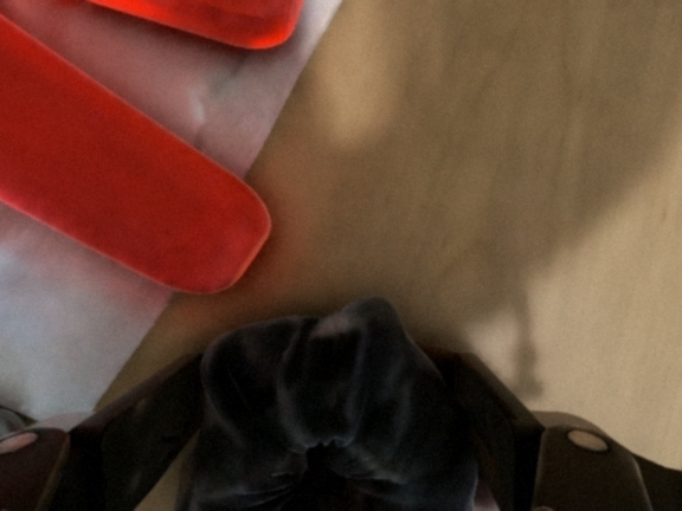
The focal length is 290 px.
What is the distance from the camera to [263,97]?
95mm

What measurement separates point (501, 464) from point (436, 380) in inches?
0.92

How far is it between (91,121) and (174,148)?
18mm

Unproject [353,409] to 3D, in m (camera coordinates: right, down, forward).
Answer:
(0.004, 0.039, 0.072)

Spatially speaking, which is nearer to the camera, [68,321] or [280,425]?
[280,425]

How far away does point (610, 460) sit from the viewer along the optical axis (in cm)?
4.0

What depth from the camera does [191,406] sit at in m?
0.086

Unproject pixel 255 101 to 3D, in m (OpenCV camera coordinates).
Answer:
(-0.027, -0.049, 0.095)

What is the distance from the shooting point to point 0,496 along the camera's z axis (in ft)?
0.130

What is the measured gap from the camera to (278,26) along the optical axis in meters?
0.082

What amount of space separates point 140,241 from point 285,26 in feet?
0.233

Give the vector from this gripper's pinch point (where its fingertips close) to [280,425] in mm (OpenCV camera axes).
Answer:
(-12, 1, -29)

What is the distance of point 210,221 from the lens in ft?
0.253

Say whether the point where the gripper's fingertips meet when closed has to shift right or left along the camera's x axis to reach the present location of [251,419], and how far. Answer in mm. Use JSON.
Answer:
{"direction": "left", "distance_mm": 20}

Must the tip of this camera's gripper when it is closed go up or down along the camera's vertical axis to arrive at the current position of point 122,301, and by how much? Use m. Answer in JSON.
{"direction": "up", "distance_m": 0.026}

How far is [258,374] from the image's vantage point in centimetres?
7.7

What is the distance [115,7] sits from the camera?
0.278 ft

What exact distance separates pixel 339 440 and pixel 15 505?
0.059 metres

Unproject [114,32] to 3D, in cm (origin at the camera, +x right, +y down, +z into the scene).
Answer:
(-6.7, -6.7, 9.2)

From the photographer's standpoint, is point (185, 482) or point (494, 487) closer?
point (494, 487)

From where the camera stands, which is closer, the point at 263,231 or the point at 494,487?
the point at 494,487

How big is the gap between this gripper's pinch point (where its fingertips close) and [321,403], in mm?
25

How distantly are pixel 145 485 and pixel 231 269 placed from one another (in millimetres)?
51

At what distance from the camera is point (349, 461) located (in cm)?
7.5

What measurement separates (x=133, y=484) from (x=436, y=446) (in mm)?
68
